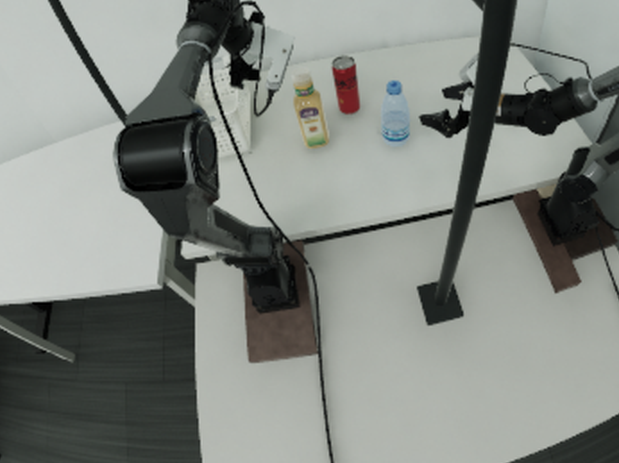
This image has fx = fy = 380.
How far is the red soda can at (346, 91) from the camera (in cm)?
94.4
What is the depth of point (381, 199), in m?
0.790
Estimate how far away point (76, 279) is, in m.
0.702
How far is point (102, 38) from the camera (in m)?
0.885
